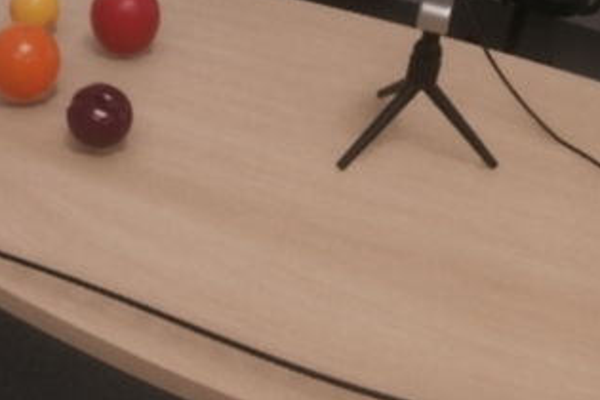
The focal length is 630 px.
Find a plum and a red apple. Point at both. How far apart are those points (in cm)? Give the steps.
Plum: pixel (103, 105), depth ≈ 48.9 cm
Red apple: pixel (117, 25), depth ≈ 62.4 cm
Gap in the image plane ≈ 8.9 cm
Depth gap = 62.4 - 48.9 = 13.5 cm
Distance = √(gap in the image plane² + depth gap²) = √(8.9² + 13.5²) = 16.2 cm
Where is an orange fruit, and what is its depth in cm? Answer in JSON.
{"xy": [29, 58], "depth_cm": 52.5}
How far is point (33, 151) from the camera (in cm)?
50.2
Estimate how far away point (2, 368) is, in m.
1.113
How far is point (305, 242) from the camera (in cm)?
44.5
